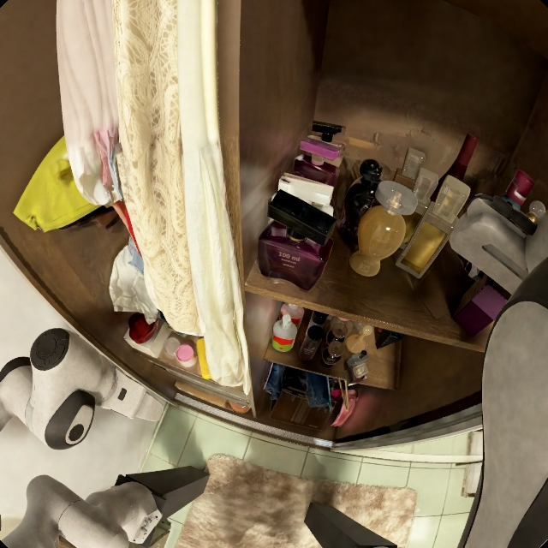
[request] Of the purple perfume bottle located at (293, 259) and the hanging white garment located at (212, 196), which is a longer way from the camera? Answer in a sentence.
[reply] It's the purple perfume bottle.
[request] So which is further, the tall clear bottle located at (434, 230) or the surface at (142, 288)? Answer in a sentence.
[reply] It's the surface at (142, 288).
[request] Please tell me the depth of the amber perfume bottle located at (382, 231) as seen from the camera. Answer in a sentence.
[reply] The camera is 284 millimeters from the amber perfume bottle located at (382, 231).
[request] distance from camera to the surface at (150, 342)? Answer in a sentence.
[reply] That's 851 millimeters.
